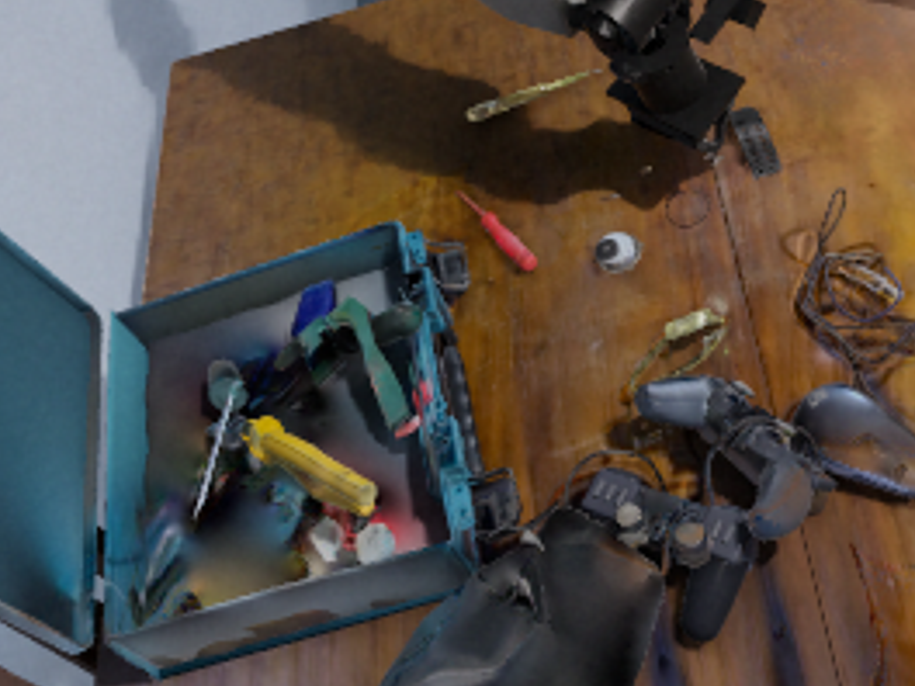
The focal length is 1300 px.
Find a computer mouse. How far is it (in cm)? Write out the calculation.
Pixel: (882, 441)
Opposite edges: (842, 476), (892, 416)
Apparent size = sqrt((892 - 842)^2 + (476 - 416)^2) = 78 px
Actual size ≈ 5.8 cm
Distance = focal length * actual size / apparent size = 1300 * 5.8 / 78 = 96.7 cm
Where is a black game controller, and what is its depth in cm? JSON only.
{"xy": [726, 549], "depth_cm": 92.3}
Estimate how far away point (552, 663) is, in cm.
93.6
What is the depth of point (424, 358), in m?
1.06
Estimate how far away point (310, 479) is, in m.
1.04
